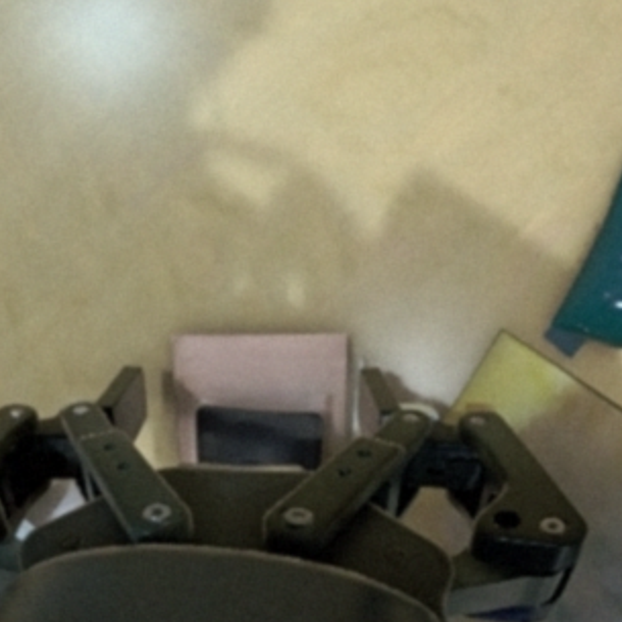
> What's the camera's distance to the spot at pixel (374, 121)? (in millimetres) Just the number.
166
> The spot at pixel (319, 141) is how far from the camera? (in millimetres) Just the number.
167
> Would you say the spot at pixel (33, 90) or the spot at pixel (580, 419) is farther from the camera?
spot at pixel (33, 90)
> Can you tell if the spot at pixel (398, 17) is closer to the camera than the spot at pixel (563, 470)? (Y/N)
N
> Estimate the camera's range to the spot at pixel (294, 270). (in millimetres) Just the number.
179
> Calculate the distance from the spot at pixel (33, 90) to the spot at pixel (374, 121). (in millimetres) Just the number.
141
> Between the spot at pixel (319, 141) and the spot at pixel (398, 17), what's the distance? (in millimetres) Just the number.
62
